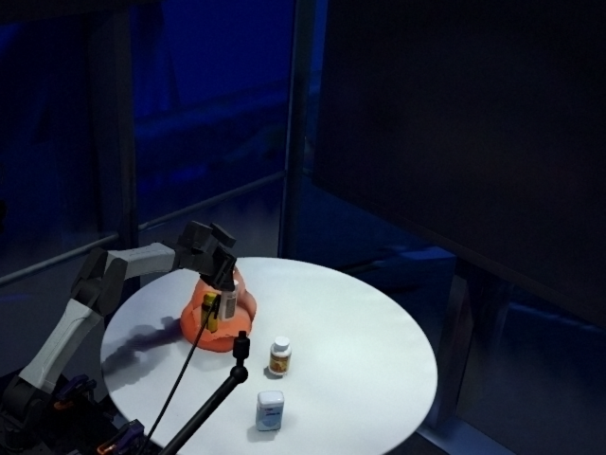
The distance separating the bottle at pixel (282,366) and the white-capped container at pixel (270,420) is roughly 20 centimeters.
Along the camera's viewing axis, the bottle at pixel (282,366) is 196 centimeters out.
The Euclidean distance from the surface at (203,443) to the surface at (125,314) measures 53 centimeters.
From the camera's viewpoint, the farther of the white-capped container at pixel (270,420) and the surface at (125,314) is the surface at (125,314).
